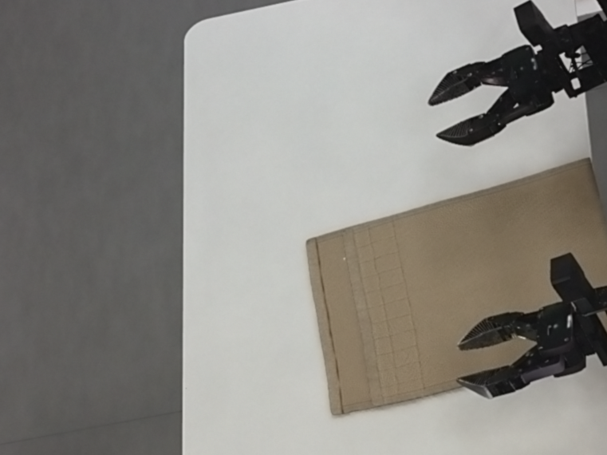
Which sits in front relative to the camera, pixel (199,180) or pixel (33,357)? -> It's pixel (199,180).
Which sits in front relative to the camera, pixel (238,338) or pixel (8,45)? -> It's pixel (238,338).
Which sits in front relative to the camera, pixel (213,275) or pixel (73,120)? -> It's pixel (213,275).
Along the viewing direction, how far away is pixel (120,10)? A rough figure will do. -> About 6.2 m.
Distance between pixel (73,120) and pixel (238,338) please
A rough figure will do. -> Estimated: 1.6 m.
